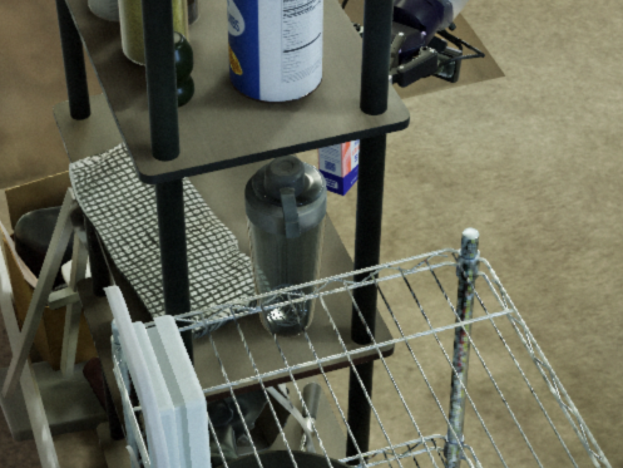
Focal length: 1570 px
the container at 288,63 observed depth: 1.63 m.
deeper of the point at 41,49 and the point at 280,50: The point at 41,49.
distance from camera to the point at 322,314: 1.92 m.
distance from camera to the point at 310,390: 2.27 m.
measured depth of the point at 85,87: 2.17 m.
